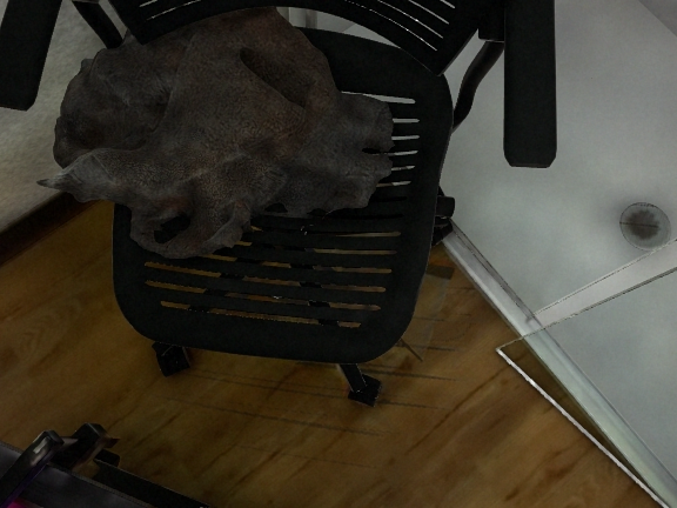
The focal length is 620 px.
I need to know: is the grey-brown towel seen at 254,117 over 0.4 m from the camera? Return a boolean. true
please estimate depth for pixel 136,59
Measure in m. Pixel 136,59 sits about 0.822 m away.
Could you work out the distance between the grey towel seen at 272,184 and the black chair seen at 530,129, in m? My estimate is 0.349 m.
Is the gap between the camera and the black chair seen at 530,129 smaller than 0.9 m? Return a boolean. true
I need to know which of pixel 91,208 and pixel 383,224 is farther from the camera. Pixel 91,208 is further.
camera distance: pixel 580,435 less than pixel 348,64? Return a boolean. false
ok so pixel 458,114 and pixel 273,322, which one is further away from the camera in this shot The farther one is pixel 458,114.
